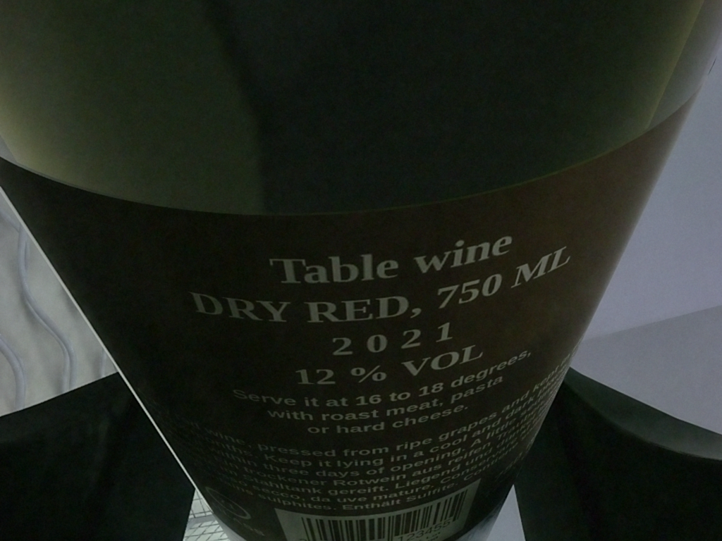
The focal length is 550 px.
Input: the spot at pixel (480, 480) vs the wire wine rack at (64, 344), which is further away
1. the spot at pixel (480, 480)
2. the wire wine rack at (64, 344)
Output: 2. the wire wine rack at (64, 344)
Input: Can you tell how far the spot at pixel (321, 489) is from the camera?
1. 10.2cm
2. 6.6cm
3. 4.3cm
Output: 2. 6.6cm
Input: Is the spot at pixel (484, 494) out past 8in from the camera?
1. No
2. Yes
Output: 1. No
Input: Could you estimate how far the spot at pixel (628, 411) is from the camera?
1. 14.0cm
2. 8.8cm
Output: 2. 8.8cm
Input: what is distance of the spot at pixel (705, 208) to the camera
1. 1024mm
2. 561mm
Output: 2. 561mm
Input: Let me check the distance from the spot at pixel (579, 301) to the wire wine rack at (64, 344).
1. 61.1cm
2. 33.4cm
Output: 2. 33.4cm
